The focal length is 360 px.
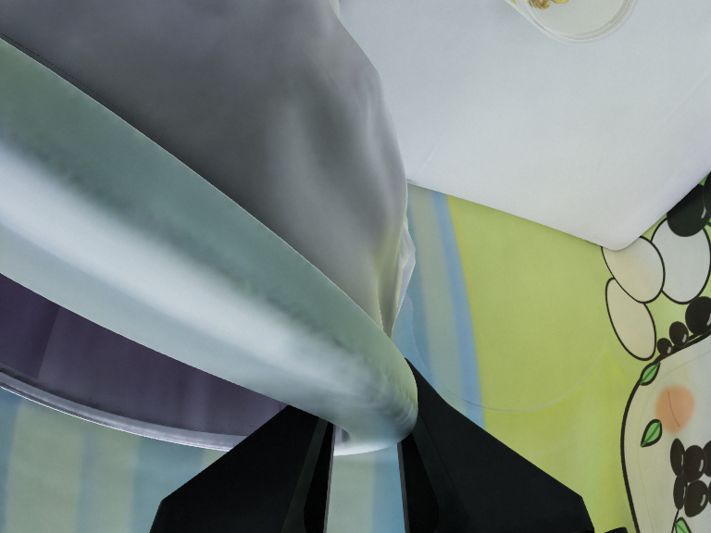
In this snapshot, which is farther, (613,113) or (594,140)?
(594,140)

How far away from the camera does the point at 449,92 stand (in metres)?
0.35

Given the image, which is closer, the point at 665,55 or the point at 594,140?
the point at 665,55

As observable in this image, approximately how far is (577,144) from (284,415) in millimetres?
485

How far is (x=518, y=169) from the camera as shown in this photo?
1.450 ft

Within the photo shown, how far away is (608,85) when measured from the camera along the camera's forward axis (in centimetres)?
31.6

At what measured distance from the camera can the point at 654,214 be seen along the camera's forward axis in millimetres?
491

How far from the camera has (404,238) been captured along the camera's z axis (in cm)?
12.3

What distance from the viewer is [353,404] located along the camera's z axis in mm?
42

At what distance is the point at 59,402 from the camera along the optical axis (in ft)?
0.55

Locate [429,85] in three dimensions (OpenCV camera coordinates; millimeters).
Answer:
(78, -193, 349)

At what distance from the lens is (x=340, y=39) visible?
0.08 m

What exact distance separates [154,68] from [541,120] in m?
0.45

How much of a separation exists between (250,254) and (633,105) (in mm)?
511

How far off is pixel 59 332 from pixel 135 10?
0.24 m

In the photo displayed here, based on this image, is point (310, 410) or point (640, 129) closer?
point (310, 410)

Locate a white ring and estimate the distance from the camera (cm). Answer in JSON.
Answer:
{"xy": [176, 282], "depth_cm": 2.0}

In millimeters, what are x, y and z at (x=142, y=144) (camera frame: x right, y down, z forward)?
(-13, -7, 19)
